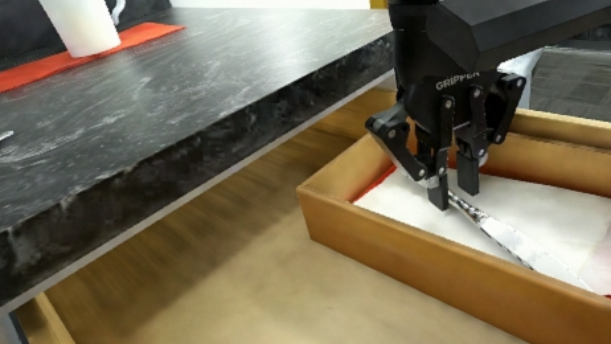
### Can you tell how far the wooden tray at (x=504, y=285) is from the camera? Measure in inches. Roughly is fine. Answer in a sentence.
The camera sees the wooden tray at (x=504, y=285) at a depth of 10 inches.

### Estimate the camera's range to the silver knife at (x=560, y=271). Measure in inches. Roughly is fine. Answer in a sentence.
The silver knife at (x=560, y=271) appears at a camera distance of 11 inches.

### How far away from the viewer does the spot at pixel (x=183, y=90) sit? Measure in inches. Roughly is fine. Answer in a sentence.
The spot at pixel (x=183, y=90) appears at a camera distance of 15 inches.

